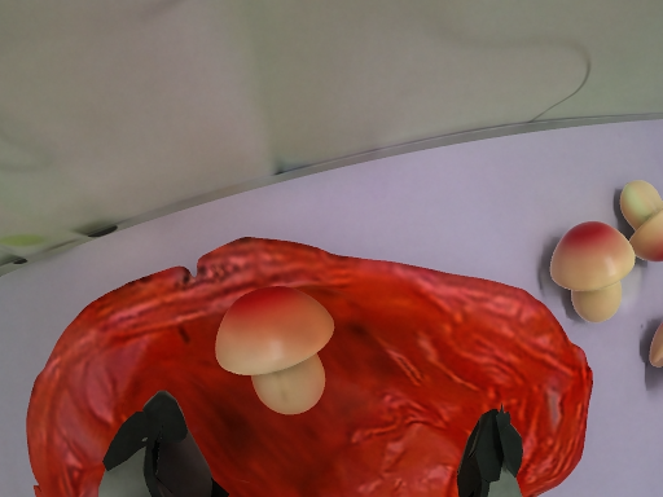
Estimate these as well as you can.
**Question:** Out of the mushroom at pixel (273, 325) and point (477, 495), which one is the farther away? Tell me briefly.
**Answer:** The farther one is the mushroom at pixel (273, 325).

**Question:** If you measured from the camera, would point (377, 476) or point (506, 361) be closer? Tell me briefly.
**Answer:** Point (506, 361) is the nearer one.

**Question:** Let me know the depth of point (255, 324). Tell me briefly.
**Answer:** It's about 15.5 cm away.

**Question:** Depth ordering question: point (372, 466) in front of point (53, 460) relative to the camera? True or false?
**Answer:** False

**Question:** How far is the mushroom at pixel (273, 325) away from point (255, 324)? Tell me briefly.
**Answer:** About 0.9 cm, straight-line.

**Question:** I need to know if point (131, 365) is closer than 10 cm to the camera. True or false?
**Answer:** False

